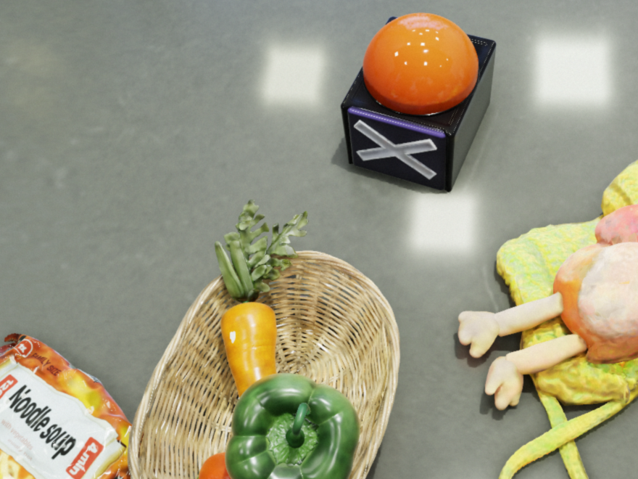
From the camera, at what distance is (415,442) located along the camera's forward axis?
2.076 feet

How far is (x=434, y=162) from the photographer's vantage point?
2.362 feet

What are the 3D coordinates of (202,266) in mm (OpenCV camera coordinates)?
(-92, 22, 732)

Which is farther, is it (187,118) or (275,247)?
(187,118)

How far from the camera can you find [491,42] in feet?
2.42

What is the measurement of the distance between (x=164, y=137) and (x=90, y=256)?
131 mm

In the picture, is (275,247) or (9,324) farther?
(9,324)

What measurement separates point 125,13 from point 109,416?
17.72 inches

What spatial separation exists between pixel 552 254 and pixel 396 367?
0.16 m

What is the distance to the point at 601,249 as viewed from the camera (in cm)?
61.1

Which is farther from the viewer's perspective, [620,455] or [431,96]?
[431,96]

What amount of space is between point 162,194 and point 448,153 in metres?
0.24

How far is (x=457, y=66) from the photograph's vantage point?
0.69 m

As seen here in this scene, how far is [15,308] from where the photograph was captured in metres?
0.73

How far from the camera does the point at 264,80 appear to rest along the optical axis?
33.09 inches

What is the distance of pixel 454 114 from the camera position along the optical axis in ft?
2.30

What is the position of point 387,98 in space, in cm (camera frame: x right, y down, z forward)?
(5.3, -10.8, 70.0)
